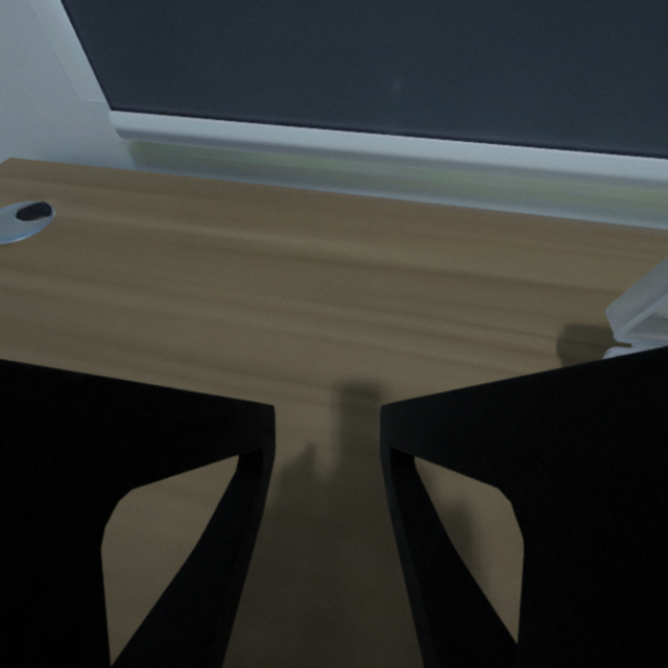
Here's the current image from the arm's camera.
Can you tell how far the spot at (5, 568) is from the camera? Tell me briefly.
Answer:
Roughly 1.8 cm from the viewpoint.
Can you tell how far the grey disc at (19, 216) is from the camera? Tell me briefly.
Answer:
Roughly 28.3 cm from the viewpoint.
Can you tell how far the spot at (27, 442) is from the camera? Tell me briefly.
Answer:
Roughly 1.9 cm from the viewpoint.
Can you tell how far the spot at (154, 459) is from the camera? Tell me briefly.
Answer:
Roughly 3.2 cm from the viewpoint.
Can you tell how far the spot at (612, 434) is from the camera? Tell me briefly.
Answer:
Roughly 1.8 cm from the viewpoint.
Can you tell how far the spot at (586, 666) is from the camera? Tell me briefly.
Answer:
Roughly 1.9 cm from the viewpoint.
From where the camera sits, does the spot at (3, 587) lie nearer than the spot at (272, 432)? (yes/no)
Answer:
yes
